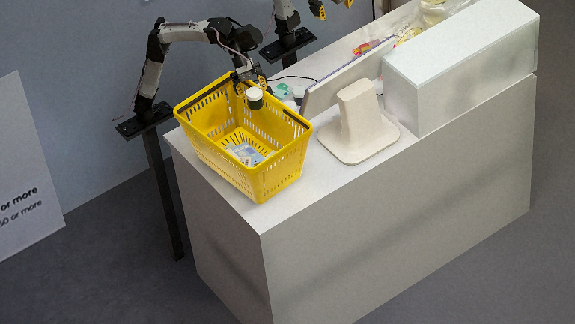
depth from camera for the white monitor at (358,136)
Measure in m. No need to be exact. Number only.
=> 4.6
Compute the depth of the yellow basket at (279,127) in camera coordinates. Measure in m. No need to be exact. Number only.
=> 4.6
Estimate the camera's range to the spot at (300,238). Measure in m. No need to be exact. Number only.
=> 4.5
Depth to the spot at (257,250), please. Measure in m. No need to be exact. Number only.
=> 4.5
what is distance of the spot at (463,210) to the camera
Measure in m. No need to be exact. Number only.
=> 5.1
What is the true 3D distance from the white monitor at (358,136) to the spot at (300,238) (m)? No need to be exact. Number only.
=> 0.4
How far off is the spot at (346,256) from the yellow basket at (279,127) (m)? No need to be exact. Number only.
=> 0.5
